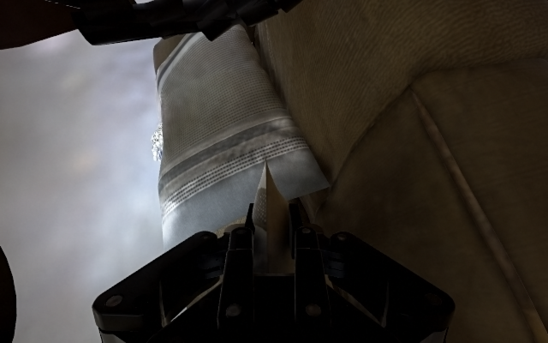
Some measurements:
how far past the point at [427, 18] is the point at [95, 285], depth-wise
approximately 81.8 centimeters
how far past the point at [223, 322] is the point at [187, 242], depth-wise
approximately 4.9 centimeters
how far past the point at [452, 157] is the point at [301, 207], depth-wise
approximately 56.2 centimeters
